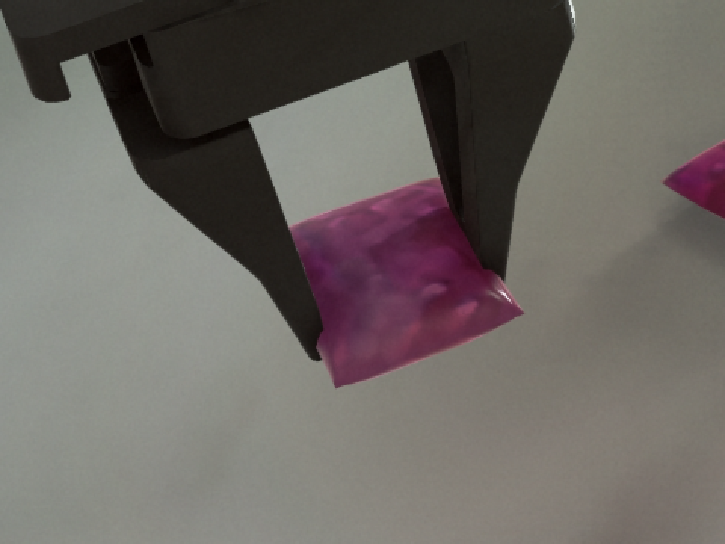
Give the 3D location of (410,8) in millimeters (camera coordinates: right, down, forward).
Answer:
(8, -43, 552)

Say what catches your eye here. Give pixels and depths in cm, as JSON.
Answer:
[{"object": "magenta packet", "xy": [382, 263], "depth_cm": 61.4}]

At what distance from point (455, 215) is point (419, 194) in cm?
1.2

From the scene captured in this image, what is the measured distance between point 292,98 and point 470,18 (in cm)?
3.2

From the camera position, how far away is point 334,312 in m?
0.609

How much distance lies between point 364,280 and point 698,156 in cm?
14.4

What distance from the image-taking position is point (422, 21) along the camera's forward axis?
1.815 ft

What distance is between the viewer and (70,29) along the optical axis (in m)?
0.535

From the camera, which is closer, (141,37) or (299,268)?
(141,37)

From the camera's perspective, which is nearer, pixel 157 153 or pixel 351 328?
pixel 157 153

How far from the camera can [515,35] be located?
557mm

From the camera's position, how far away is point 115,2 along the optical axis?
53.8cm

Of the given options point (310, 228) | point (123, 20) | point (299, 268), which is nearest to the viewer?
point (123, 20)

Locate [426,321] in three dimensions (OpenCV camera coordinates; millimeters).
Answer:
(12, 9, 604)

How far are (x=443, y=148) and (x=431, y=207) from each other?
0.63 inches

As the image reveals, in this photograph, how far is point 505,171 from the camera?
0.588 metres

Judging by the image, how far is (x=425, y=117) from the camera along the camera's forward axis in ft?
2.038

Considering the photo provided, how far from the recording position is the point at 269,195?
56.9cm
